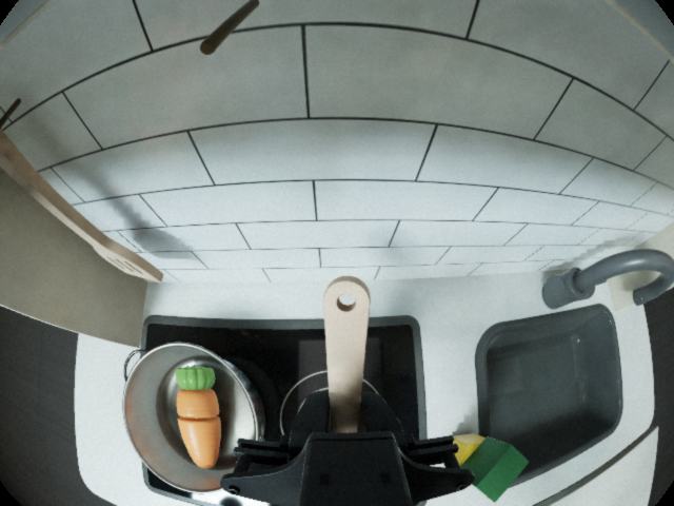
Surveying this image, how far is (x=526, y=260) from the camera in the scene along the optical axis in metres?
0.234

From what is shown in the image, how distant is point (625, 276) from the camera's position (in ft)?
0.750

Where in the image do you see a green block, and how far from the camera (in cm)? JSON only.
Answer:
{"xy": [497, 468], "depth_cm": 12.7}

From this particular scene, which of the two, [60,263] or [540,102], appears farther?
[60,263]

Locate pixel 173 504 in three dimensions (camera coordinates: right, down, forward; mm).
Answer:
(-161, 248, 162)

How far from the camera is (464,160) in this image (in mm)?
114

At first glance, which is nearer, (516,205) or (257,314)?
(516,205)

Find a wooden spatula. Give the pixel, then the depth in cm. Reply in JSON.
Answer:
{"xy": [99, 239], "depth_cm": 11.6}

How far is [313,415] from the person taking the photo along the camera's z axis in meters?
0.115

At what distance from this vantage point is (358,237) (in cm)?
18.2

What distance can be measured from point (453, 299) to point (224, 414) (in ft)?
0.782

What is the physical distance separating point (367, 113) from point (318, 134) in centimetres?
2.1

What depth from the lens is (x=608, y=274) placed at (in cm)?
16.9

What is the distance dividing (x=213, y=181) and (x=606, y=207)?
26.2 centimetres

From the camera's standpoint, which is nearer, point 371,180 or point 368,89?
point 368,89

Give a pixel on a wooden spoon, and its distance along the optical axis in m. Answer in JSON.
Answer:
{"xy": [338, 324], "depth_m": 0.115}

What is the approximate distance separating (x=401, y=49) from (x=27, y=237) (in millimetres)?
231

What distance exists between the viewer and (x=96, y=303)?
0.567ft

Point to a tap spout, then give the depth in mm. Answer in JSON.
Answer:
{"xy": [620, 265], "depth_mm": 155}

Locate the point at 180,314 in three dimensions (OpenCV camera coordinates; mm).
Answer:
(-155, 61, 244)

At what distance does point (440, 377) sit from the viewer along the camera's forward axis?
225 mm
